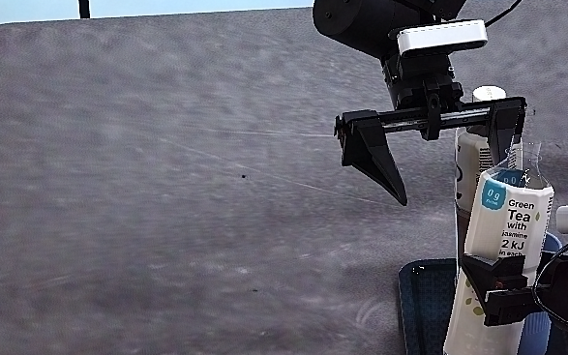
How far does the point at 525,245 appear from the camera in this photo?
10.592 feet

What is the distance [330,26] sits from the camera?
3362 mm

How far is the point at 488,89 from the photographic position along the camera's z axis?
11.473 ft

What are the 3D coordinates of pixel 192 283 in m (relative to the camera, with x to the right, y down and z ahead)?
(-0.087, 0.101, 3.627)

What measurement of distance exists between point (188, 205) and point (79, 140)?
17.9 centimetres

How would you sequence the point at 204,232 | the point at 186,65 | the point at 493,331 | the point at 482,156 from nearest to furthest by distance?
the point at 493,331 → the point at 482,156 → the point at 204,232 → the point at 186,65

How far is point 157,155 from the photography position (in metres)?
3.851

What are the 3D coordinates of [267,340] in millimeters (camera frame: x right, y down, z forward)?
(-15, 150, 3535)

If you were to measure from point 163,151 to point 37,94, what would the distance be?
0.613 ft

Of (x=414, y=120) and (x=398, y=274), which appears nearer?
(x=414, y=120)

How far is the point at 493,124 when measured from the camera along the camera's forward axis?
336.2cm

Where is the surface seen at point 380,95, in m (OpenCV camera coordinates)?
(0.100, -0.085, 3.951)

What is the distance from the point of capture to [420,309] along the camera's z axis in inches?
140.44

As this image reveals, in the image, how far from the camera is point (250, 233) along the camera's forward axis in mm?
3708

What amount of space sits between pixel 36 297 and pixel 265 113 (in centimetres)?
41.7

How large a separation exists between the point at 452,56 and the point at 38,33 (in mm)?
446

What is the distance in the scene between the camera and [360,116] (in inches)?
131.02

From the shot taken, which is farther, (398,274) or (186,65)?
(186,65)

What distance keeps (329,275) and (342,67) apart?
16.87 inches

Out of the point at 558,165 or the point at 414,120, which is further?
the point at 558,165

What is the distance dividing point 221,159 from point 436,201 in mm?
234

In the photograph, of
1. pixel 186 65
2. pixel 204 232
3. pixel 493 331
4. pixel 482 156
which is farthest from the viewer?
pixel 186 65

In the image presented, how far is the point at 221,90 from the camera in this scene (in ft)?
13.026
